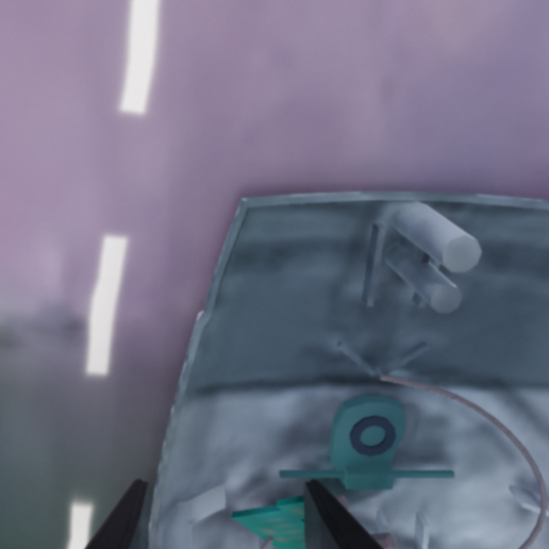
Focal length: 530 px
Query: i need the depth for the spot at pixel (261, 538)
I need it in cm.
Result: 11.9
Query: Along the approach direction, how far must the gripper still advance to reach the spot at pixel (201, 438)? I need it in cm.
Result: 0.7
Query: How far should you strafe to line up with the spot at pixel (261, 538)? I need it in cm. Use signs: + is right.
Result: 0.9
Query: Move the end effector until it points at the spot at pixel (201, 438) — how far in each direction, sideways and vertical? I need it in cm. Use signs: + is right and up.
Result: (-0.5, 1.1)
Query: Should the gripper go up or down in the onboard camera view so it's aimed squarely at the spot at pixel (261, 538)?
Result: down
